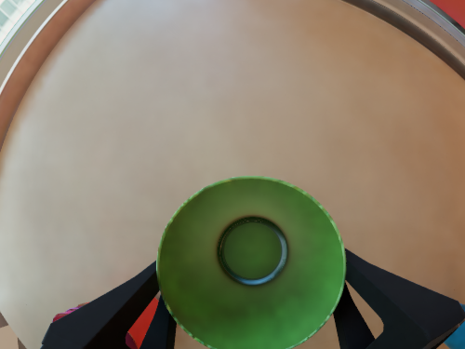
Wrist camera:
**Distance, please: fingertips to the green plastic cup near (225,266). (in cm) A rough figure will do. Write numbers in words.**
six centimetres

